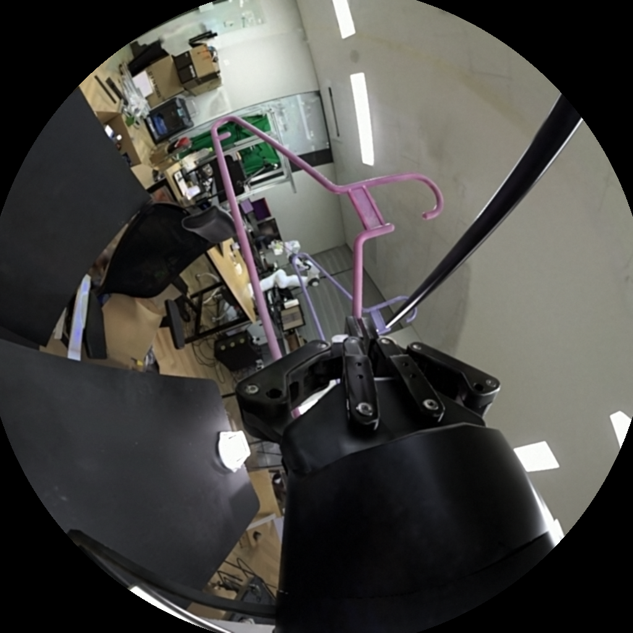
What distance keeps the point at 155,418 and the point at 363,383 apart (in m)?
0.73

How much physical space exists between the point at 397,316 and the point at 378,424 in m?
0.43

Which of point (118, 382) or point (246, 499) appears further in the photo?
point (246, 499)

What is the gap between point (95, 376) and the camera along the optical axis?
0.36 meters

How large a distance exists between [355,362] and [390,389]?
0.02m

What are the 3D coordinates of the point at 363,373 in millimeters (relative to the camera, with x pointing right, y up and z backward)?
(20, -23, -92)

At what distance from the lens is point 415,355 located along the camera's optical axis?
0.389 ft

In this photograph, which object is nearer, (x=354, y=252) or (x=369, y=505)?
(x=369, y=505)

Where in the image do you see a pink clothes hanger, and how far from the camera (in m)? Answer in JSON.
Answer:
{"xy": [360, 204], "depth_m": 0.180}

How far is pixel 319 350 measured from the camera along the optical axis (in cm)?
11.7

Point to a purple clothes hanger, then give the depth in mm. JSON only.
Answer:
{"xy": [296, 268], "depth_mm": 465}

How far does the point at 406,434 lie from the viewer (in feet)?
0.22

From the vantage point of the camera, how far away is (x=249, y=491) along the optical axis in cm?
81.7

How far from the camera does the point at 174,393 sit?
2.218 feet

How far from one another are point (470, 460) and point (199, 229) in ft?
2.66

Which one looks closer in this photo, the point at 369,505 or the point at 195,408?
the point at 369,505

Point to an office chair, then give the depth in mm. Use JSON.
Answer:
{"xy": [179, 233], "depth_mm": 729}

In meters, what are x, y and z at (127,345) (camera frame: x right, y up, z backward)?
(-0.823, -0.125, -0.749)

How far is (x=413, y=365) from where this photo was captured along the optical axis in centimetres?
9.8

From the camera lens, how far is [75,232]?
33.2cm
